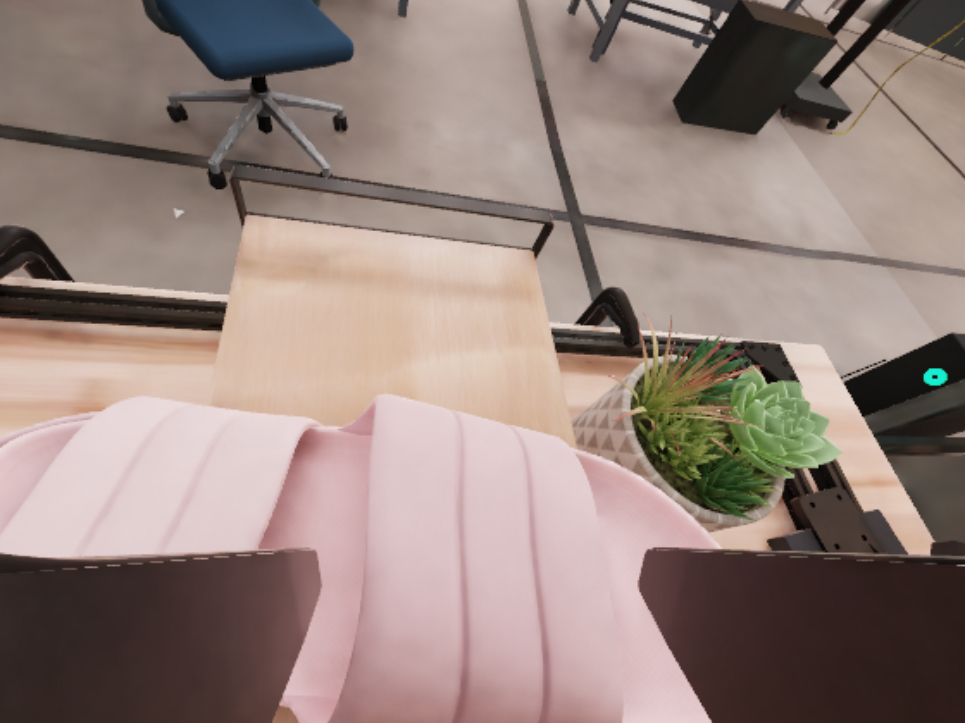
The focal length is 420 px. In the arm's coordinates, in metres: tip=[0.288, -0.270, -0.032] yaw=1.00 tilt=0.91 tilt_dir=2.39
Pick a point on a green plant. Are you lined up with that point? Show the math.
Green plant: at (695, 458)
Going straight down, the gripper lands at: (463, 571)
Error right in the picture ~ 0.180 m
Error up in the picture ~ 0.077 m
Picture right, in the arm's axes = (cos(yaw), sin(yaw)) = (cos(1.00), sin(1.00)) = (0.540, 0.841)
Picture up, in the arm's axes = (-sin(yaw), cos(yaw)) = (-0.841, 0.540)
Move = error right * picture right + error up * picture up = 0.180 * (0.540, 0.841) + 0.077 * (-0.841, 0.540) = (0.032, 0.193) m
New position = tip + move = (0.288, -0.270) + (0.032, 0.193) = (0.320, -0.077) m
Length of the move = sqrt(0.032**2 + 0.193**2) = 0.196 m
Lined up (within 0.02 m)? 0.196 >= 0.02, so no
